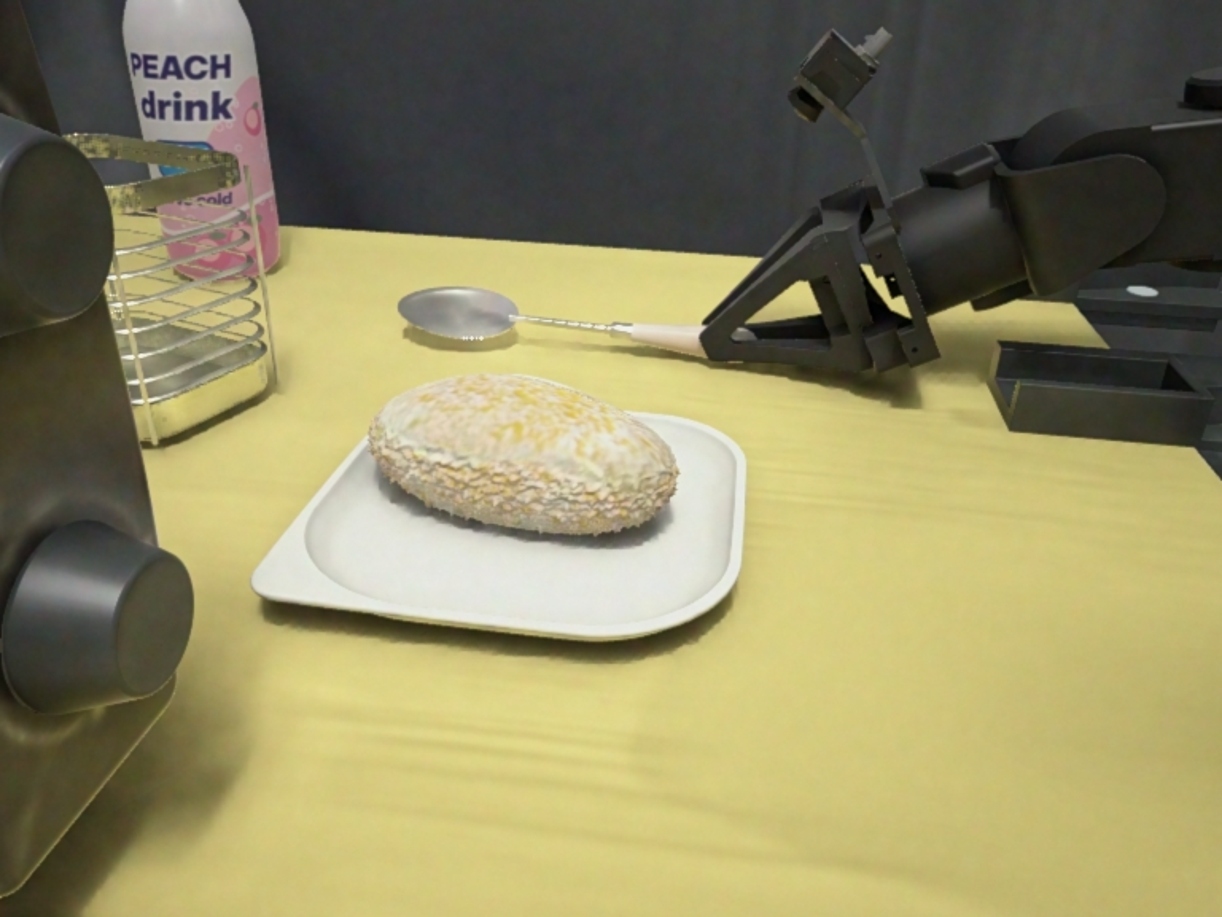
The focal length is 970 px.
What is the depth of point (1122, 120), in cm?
39.5
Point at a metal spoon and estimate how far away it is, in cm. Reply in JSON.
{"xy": [433, 312], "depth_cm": 49.9}
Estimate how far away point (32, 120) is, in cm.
16.3
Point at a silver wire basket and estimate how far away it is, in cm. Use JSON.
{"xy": [183, 397], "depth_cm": 38.7}
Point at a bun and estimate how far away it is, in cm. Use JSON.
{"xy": [557, 484], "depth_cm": 30.9}
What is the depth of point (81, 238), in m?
0.154
